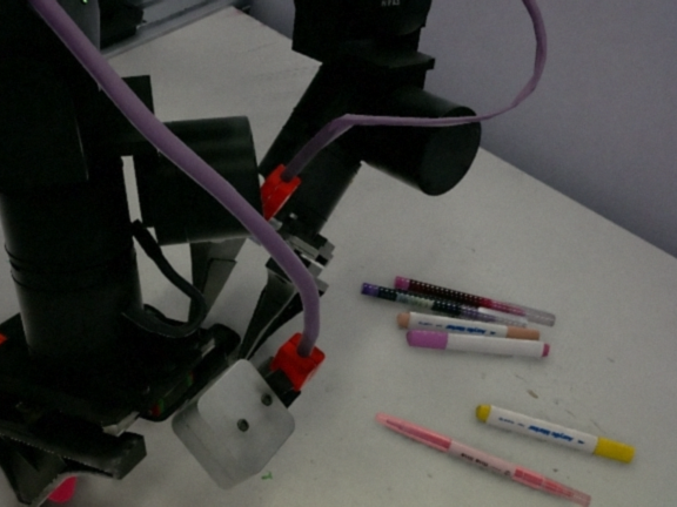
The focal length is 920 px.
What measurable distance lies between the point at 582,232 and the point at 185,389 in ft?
1.90

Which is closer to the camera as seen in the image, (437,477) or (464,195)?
(437,477)

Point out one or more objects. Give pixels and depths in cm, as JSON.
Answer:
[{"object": "dark red pen", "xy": [470, 301], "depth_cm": 76.6}, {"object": "purple pen cap", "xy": [415, 335], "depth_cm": 70.8}, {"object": "thin pink pen", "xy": [435, 441], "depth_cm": 63.5}, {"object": "yellow pen cap", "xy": [617, 448], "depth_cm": 68.5}]

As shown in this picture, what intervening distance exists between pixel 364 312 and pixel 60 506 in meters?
0.29

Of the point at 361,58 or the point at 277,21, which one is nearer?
the point at 361,58

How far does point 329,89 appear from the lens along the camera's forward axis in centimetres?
57.5

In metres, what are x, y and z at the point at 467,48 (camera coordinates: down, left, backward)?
(-0.222, -0.139, -0.999)

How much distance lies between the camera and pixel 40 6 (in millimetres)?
309

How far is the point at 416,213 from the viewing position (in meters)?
0.85

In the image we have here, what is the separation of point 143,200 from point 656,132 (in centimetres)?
68.4

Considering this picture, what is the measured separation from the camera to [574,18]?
93.0cm

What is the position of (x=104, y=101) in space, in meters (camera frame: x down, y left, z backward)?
(-0.065, 0.101, -0.395)

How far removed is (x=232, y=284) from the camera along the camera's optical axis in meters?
0.70

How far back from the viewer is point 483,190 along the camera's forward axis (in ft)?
3.03

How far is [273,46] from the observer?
1.01m

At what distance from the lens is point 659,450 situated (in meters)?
0.72

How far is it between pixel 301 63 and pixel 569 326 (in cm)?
41.4

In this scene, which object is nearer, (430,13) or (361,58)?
(361,58)
